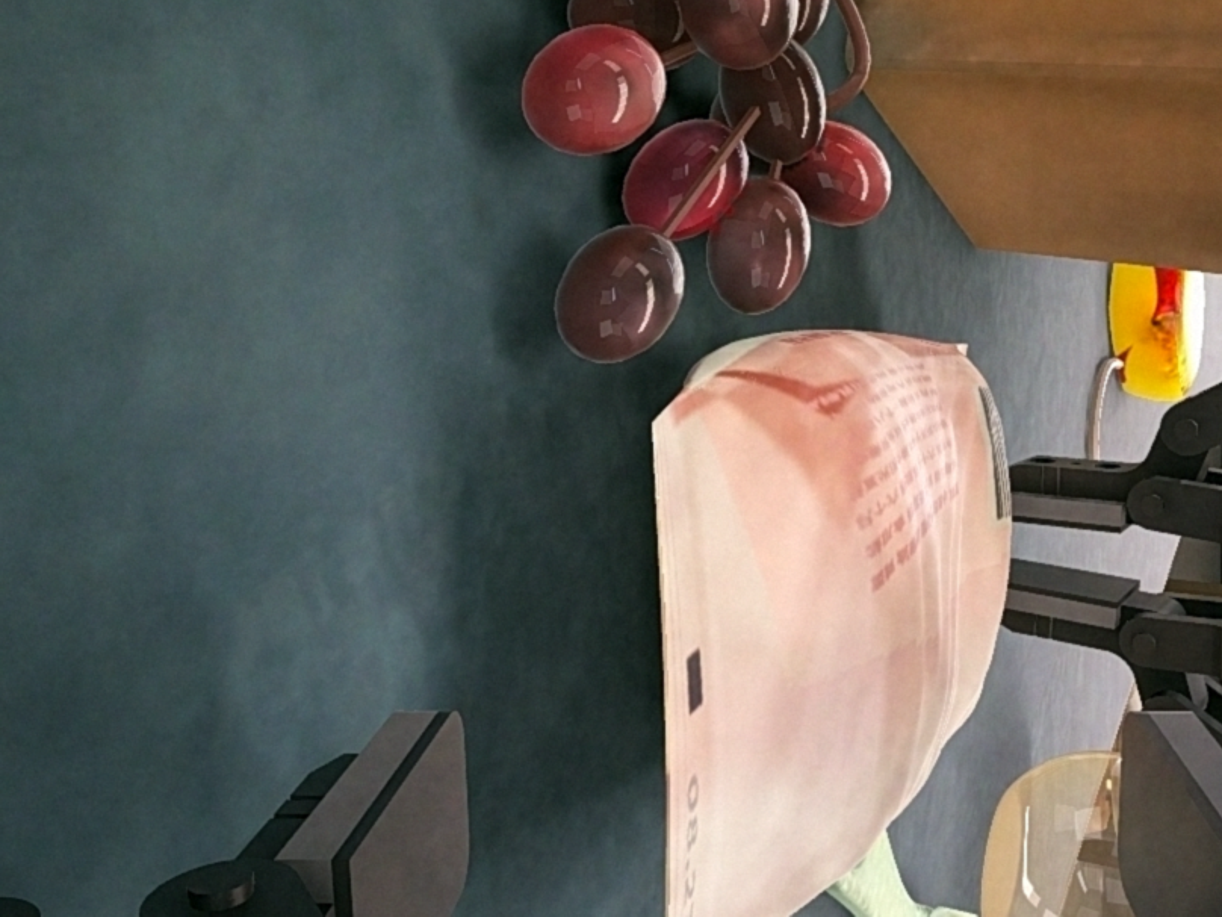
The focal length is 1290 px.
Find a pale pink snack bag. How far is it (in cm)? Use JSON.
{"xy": [767, 507], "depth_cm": 19.4}
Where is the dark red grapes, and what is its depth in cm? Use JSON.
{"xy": [616, 31], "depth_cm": 18.2}
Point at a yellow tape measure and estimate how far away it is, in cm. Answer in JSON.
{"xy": [1174, 303], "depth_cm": 57.6}
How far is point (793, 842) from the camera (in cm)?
20.3
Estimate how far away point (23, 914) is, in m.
0.101
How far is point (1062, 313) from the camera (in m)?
0.514
